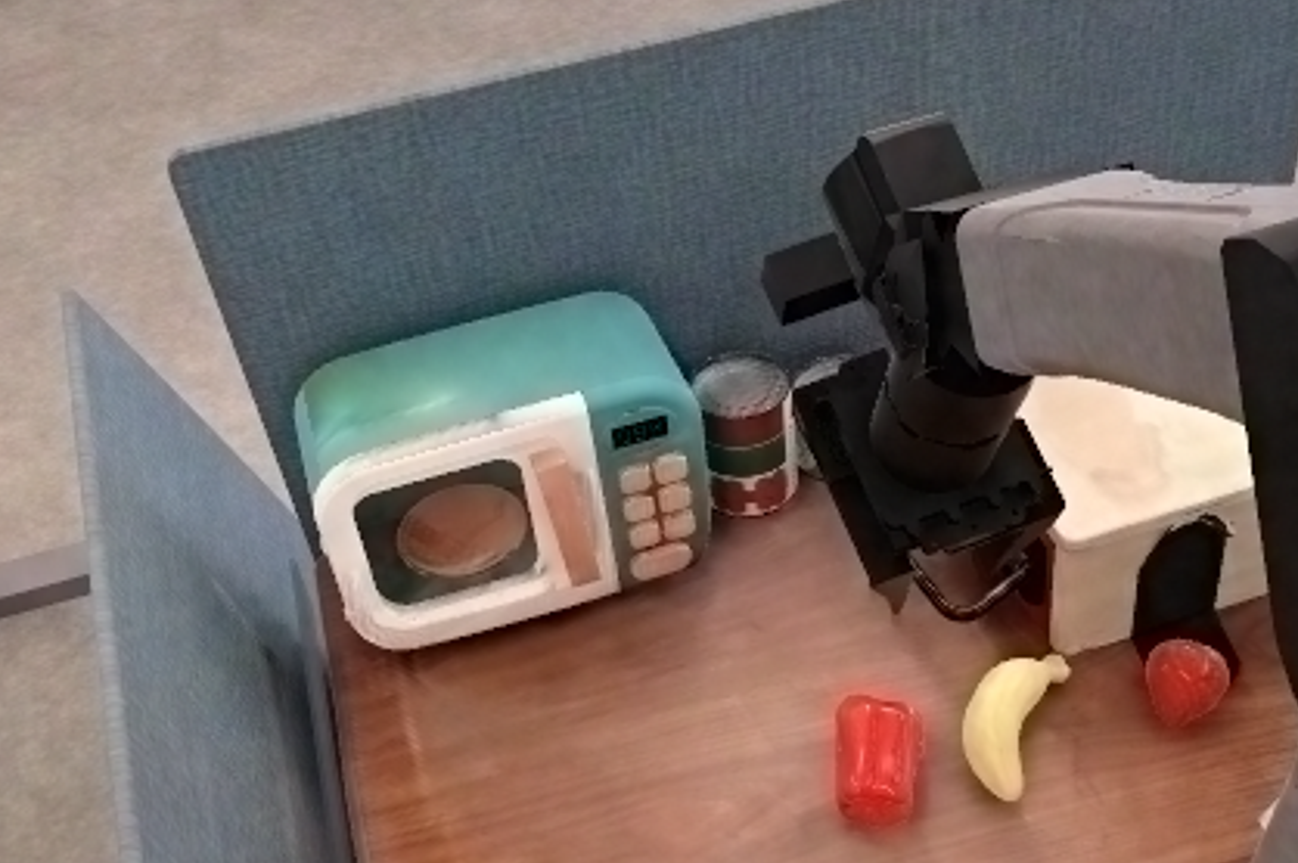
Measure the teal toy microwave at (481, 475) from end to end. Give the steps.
True size ≈ 21.7 cm
Opposite edges: (317, 520), (701, 415)
Apparent size = √((701 - 317)² + (520 - 415)²) = 398 px
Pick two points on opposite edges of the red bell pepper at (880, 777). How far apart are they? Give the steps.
True size ≈ 6.5 cm
Opposite edges: (880, 698), (880, 828)
Apparent size = 828 - 698 = 130 px
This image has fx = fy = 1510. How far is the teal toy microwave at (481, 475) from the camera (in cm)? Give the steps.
Distance from the camera = focal length · true size / apparent size = 1510 · 21.7 / 398 = 82.3 cm
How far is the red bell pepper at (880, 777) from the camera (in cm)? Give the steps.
Distance from the camera = focal length · true size / apparent size = 1510 · 6.5 / 130 = 75.5 cm
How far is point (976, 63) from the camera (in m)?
0.873
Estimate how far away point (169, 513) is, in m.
0.916
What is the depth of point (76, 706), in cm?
184.1
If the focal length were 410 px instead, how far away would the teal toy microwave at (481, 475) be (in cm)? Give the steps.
Distance from the camera = focal length · true size / apparent size = 410 · 21.7 / 398 = 22.4 cm
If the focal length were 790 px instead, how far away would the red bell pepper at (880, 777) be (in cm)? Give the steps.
Distance from the camera = focal length · true size / apparent size = 790 · 6.5 / 130 = 39.5 cm
